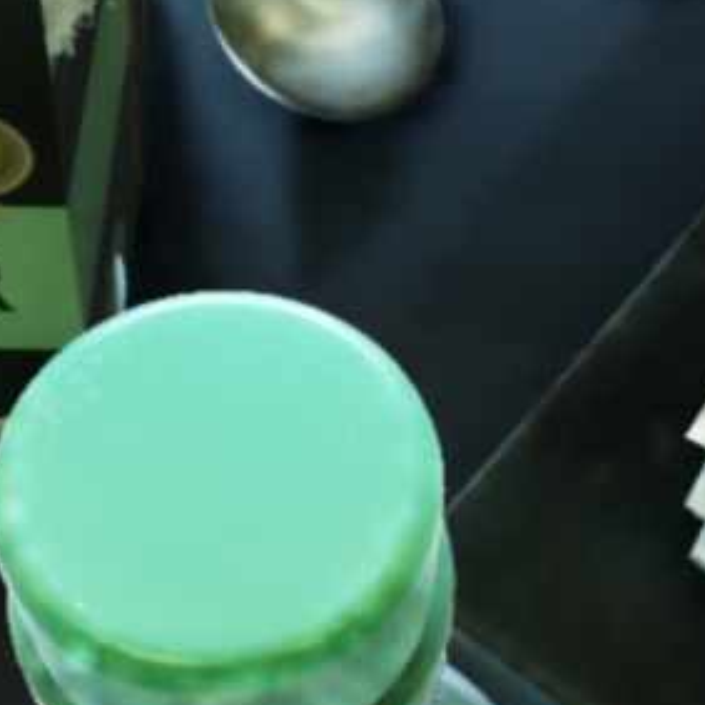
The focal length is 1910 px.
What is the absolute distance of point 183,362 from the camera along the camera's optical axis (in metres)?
0.106

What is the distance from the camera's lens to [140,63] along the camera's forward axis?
0.321 meters

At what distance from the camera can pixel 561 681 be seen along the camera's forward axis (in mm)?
229

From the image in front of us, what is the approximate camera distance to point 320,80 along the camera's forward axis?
0.310m

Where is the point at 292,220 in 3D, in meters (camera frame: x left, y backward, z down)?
(0.010, -0.318, -0.022)

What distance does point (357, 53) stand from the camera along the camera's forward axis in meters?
0.310

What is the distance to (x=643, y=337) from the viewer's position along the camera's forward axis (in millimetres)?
259

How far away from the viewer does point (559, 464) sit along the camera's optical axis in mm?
246

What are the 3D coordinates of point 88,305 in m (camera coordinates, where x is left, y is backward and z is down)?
(0.036, -0.261, -0.006)

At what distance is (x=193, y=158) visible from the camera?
32.6cm

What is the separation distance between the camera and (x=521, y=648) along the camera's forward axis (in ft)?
0.756

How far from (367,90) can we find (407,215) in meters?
0.022

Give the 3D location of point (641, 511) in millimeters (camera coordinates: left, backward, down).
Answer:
(-37, -244, 20)
